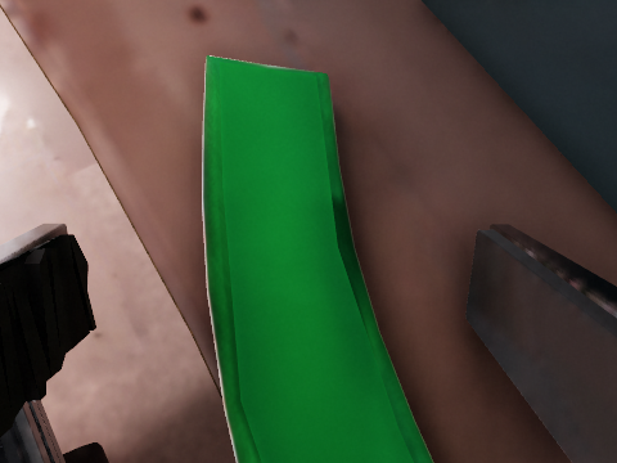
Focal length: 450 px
Looking at point (468, 148) and point (374, 427), the camera sits closer to point (374, 427).
The estimated depth of point (293, 85) from the camera is 99 mm.
The 3D distance between the bright green curved strip at (324, 344) and point (374, 427) comes to 16 mm.
Ranking the bright green curved strip at (324, 344) and point (19, 3) by depth, the farther comes out as point (19, 3).
The distance between the lens and point (260, 414) is 74 mm.
Relative to the camera, point (370, 380) sits at a depth of 76 mm.
The segment joining point (301, 219) and point (293, 85) has a length of 32 mm.
The z-distance from the camera to point (301, 219) is 87 mm.
